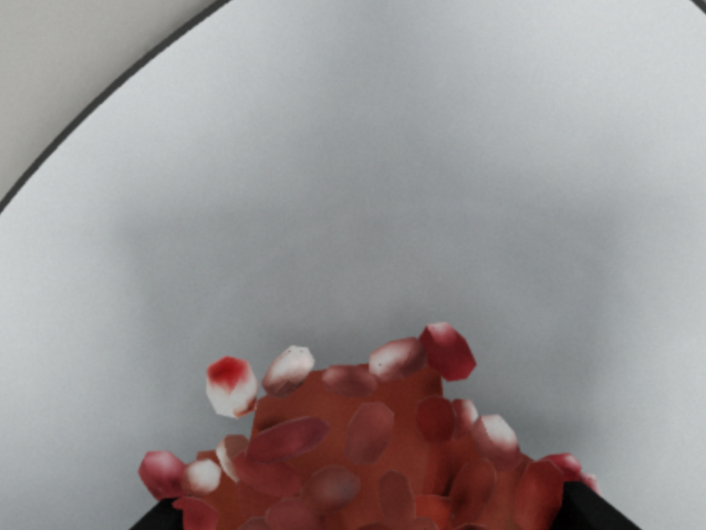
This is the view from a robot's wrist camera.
Check: the spot at (210, 34) nearer than 5cm to camera?
Answer:
No
The spot at (59, 32) and the spot at (520, 364): which is further from the camera?
Answer:
The spot at (520, 364)
How far into the scene is the spot at (544, 299), counting from the camera?
Answer:
Approximately 12.8cm
Along the viewing direction, how far away is the spot at (549, 435)?
Answer:
Approximately 14.3cm
Give the depth of the spot at (560, 254) relative to the camera.
Answer:
Approximately 12.3cm
What's the distance to the spot at (666, 421) from the camera position?
Answer:
Approximately 14.0cm
dist the spot at (549, 435) to the spot at (666, 421)?
Answer:
Approximately 2.6cm
